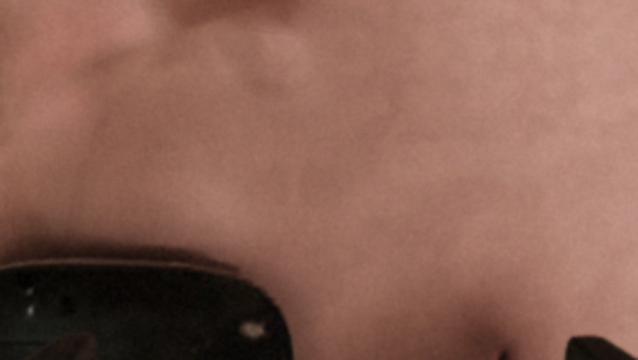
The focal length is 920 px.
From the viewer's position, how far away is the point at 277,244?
162 millimetres

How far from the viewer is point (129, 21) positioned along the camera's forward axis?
0.519ft

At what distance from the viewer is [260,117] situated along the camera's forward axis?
0.160 metres

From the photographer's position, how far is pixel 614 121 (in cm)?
16.0

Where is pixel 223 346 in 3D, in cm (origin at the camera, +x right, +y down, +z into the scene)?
(-1.6, 2.7, 15.3)

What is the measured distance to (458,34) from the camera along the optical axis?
6.24 inches

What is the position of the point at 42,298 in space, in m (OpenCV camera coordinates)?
(-0.046, 0.020, 0.152)

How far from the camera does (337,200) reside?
0.529 ft

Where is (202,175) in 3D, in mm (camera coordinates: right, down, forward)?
(-20, -1, 161)

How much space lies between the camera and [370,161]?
161mm

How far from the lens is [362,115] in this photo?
0.160 m

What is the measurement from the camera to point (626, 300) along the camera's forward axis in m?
0.163
